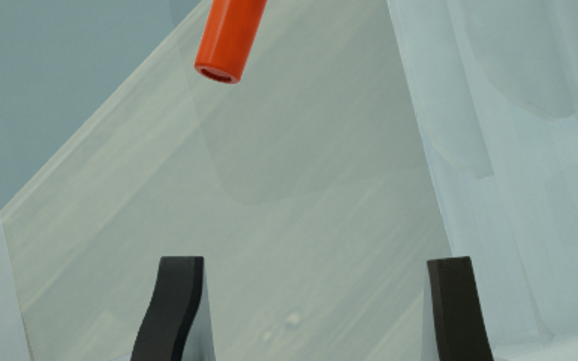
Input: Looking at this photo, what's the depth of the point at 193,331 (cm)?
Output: 14.9 centimeters
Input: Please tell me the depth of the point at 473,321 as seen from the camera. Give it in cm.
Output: 14.7 centimeters
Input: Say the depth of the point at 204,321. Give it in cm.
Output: 15.5 centimeters
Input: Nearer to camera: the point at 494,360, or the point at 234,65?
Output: the point at 494,360
